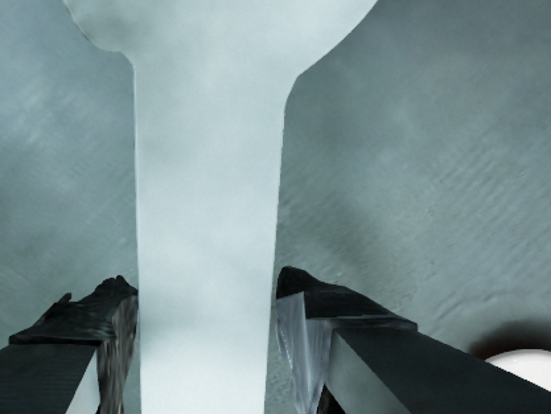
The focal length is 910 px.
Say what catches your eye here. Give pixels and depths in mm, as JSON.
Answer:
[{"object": "toy wrench", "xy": [206, 12], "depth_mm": 116}]

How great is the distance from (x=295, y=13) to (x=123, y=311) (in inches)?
2.02

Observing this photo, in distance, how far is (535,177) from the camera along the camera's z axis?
22.4cm

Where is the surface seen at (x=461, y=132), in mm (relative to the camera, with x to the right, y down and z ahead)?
(43, -17, 215)

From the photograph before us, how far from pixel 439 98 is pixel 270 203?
90mm

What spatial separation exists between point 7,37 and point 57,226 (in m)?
0.05

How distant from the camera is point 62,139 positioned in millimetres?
203

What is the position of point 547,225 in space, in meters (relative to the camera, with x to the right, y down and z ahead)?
(0.067, 0.005, 0.232)

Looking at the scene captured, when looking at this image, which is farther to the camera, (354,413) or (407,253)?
(407,253)

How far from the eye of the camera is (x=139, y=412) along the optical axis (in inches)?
9.70

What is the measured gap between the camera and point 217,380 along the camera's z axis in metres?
0.15

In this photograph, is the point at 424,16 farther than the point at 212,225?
Yes

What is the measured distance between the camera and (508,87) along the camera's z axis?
0.21m

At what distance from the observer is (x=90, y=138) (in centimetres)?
20.3

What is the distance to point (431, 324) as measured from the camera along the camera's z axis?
0.24 metres

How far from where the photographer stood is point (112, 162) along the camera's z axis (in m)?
0.21

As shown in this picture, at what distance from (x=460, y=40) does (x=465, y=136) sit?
0.02m

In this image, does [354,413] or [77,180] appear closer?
[354,413]
